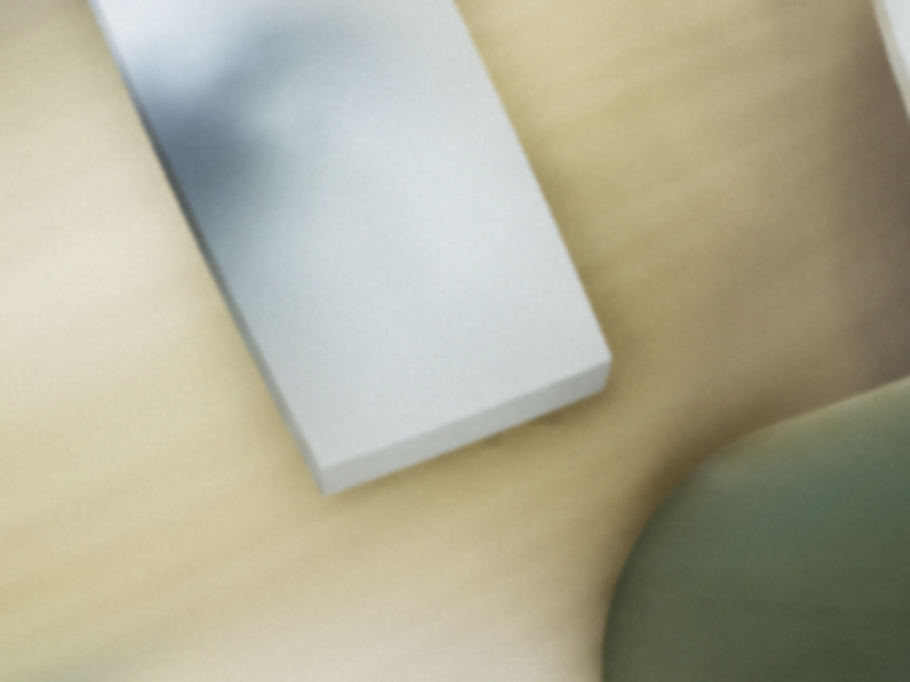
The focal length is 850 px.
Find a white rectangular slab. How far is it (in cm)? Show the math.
Position in the image: (327, 82)
Edge pixels: (166, 177), (472, 39)
Apparent span = sqrt((472 - 166)^2 + (177 - 39)^2) = 336 px
True span ≈ 5.5 cm
Depth = focal length * true span / apparent span = 850 * 5.5 / 336 = 13.9 cm
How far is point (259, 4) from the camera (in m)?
0.139
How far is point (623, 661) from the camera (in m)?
0.101
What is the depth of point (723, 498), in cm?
9.7
